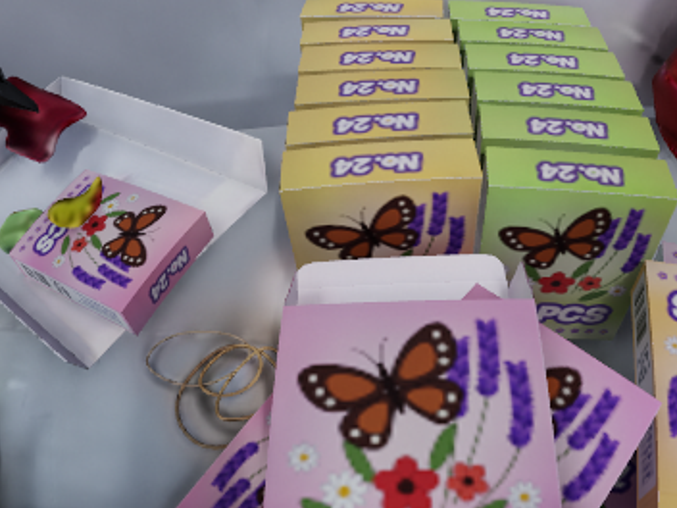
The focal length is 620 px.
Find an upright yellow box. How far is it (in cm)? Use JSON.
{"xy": [345, 33], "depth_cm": 24.2}
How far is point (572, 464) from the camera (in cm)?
15.3
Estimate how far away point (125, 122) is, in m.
0.336
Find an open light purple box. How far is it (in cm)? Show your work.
Position in the image: (454, 455)
Edges: (267, 470), (555, 460)
Span in pixels = sqrt((555 - 267)^2 + (470 - 460)^2) = 288 px
Actual span: about 6.4 cm
Distance from the camera = focal length * actual span / span in pixels = 620 * 6.4 / 288 = 13.8 cm
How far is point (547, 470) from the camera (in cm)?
13.3
